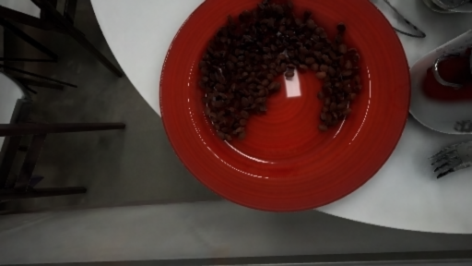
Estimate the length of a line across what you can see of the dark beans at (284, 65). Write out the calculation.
Physical size ≈ 2.2 cm
Edges: (275, 60), (292, 69)
Size in pixels = √((292 − 275)² + (69 − 60)²) = 19 px
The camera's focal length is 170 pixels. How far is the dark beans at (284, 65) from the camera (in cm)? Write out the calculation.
Distance from the camera = focal length × physical size ÷ size in pixels = 170 × 2.2 ÷ 19 = 19.7 cm
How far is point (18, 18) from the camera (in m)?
0.598
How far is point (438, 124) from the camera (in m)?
0.163
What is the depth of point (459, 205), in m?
0.175
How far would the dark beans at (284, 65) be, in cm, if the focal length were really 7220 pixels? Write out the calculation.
Distance from the camera = focal length × physical size ÷ size in pixels = 7220 × 2.2 ÷ 19 = 836.0 cm
